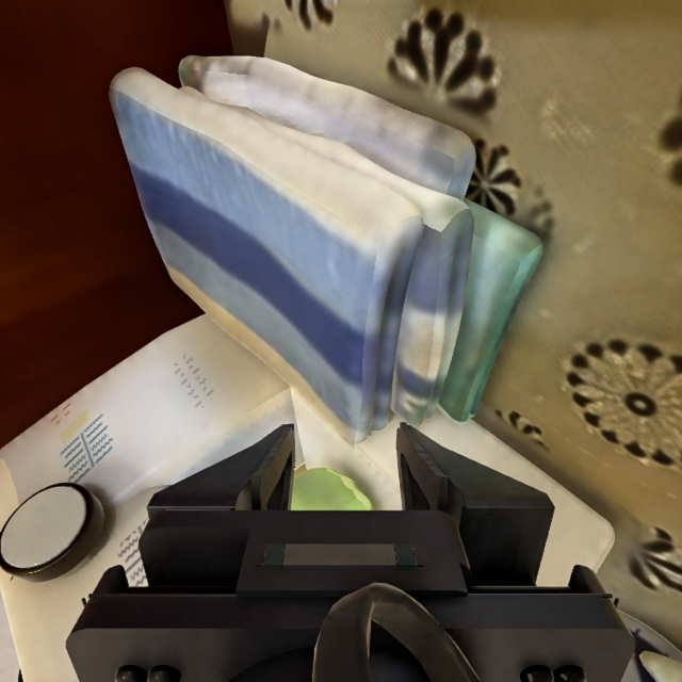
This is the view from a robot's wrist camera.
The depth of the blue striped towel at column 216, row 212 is 26 centimetres.
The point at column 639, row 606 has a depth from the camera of 26 centimetres.
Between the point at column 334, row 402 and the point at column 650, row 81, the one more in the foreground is the point at column 650, row 81.
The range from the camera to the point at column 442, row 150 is 18 centimetres.
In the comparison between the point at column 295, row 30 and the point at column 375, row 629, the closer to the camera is the point at column 375, row 629.
